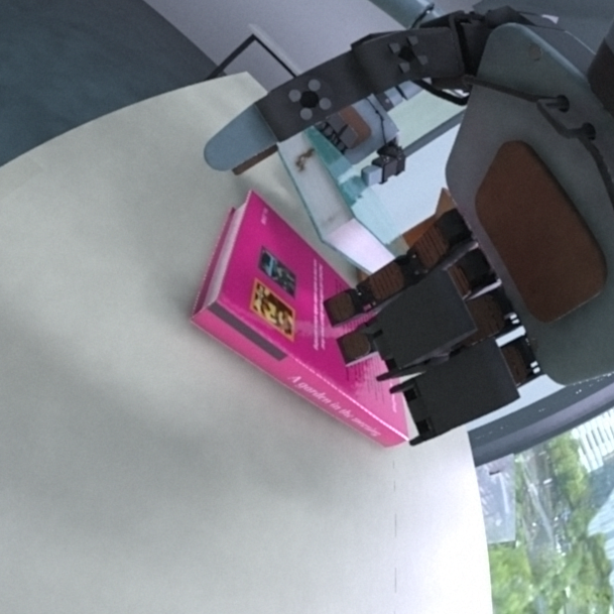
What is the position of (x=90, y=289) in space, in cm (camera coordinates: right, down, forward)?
(-11.3, -1.0, 16.1)

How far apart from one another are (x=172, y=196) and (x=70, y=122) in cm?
156.6

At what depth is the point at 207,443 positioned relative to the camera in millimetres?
177

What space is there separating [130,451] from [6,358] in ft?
0.231

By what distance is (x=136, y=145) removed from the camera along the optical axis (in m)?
0.248

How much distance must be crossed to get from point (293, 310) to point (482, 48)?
0.206 meters

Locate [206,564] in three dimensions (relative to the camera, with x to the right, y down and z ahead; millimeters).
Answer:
(-47, 125, 135)

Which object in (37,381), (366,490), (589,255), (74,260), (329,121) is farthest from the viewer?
(329,121)

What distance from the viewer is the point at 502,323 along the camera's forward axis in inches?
5.47

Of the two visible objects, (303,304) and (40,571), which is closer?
(40,571)

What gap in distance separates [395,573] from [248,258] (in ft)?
0.971

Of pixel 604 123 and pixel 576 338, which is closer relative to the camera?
pixel 604 123

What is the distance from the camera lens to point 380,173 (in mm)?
418

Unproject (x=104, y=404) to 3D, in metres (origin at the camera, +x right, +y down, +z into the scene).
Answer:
(-0.093, 0.045, 0.139)

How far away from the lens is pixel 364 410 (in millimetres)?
279

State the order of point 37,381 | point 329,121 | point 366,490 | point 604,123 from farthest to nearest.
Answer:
point 329,121
point 366,490
point 37,381
point 604,123

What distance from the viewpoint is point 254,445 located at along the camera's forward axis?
20.3 centimetres

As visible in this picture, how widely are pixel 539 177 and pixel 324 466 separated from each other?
23.1 centimetres

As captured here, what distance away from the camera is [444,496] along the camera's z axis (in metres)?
0.407

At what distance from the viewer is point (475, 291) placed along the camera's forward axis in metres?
0.166

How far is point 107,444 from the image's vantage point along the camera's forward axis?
0.131 metres

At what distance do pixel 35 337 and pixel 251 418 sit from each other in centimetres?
13.6

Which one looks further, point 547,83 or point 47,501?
point 47,501
